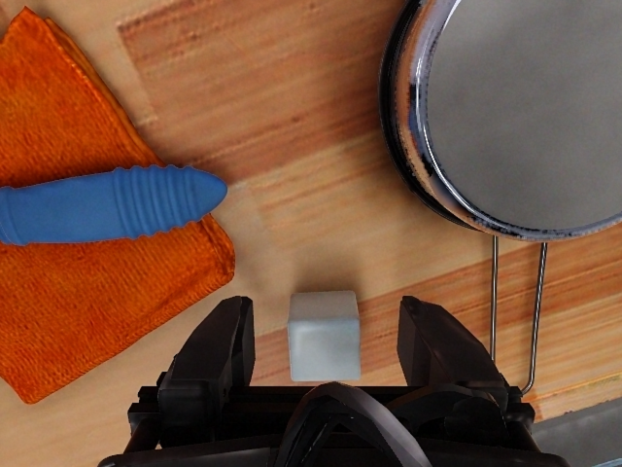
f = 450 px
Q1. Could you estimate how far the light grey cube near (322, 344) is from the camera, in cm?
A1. about 15.2 centimetres

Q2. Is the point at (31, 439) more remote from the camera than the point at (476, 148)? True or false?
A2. true

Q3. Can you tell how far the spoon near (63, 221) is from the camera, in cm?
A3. about 14.2 centimetres

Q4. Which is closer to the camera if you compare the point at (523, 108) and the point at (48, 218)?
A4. the point at (523, 108)

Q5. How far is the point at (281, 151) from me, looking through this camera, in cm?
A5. about 15.6 centimetres

